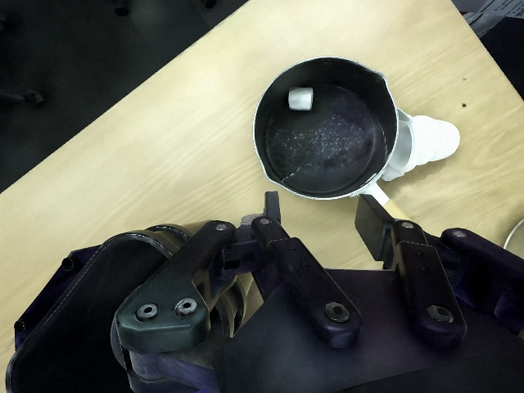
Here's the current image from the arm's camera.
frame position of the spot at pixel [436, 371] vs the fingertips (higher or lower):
lower
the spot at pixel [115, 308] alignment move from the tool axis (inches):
9 left, 8 down
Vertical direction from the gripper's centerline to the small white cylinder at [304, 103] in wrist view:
up
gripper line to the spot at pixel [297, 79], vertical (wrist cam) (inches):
3 up
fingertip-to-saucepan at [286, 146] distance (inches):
10
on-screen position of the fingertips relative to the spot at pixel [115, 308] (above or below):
above
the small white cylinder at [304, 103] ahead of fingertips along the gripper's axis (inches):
9
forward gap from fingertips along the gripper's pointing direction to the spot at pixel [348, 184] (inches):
8
